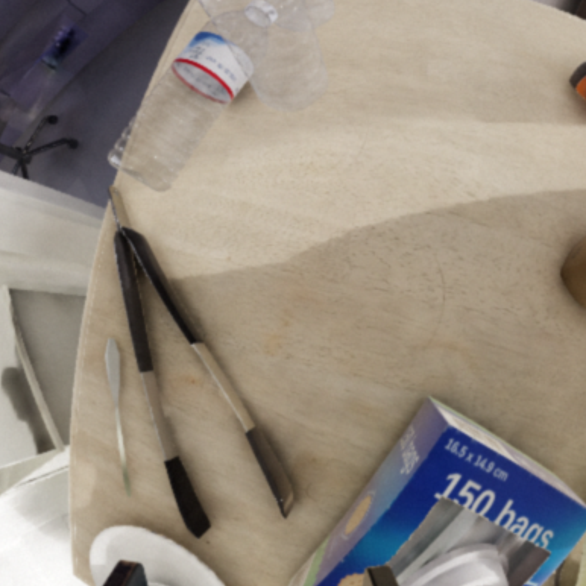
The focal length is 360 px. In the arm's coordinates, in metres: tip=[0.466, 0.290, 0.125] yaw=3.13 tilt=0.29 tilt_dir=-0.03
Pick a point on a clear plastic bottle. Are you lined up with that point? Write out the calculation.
Clear plastic bottle: pixel (166, 132)
Spot straight below the gripper: (330, 438)
Error right in the image ≈ -0.114 m
Error up in the image ≈ 0.230 m
Image right, in the arm's axes = (cos(yaw), sin(yaw)) = (cos(3.13), sin(3.13)) = (-1.000, 0.012)
Image up, in the arm's axes = (-sin(yaw), cos(yaw)) = (-0.012, -1.000)
Move = error right × image right + error up × image up = -0.114 × (-1.000, 0.012) + 0.230 × (-0.012, -1.000) = (0.111, -0.231) m
Target = tip + move = (0.466, 0.290) + (0.111, -0.231) = (0.577, 0.059) m
Length of the move = √(0.111² + (-0.231)²) = 0.256 m
Lined up (within 0.02 m)? 0.256 ≥ 0.02, so no
